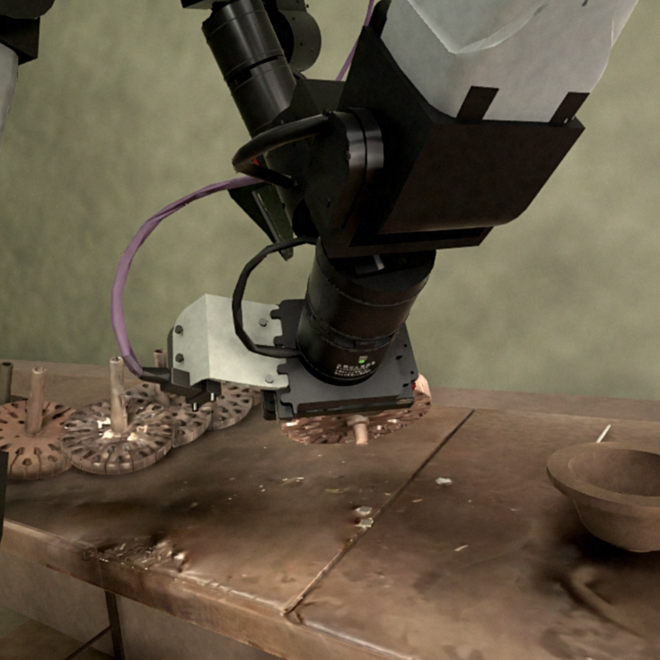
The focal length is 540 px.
Query: Please verify whether the lens is less than 1000 mm from pixel column 0, row 373. Answer yes or no.
Result: yes
Query: Please verify whether the lens is less than 300 mm from pixel column 476, row 550. Answer yes or no.
Result: no
Query: Please verify whether the lens is less than 200 mm from pixel column 374, row 550. Answer yes or no.
Result: no
Query: Please verify whether the lens is less than 500 mm from pixel column 603, row 504. Answer yes or no.
Result: yes
Query: Please verify whether the lens is less than 1000 mm from pixel column 576, row 165. Answer yes or no.
Result: yes
Query: Please verify whether the lens is less than 300 mm from pixel column 278, row 533. Answer yes or no.
Result: no
Query: From where this photo was taken, how far away is pixel column 256, row 580?
Result: ~385 mm
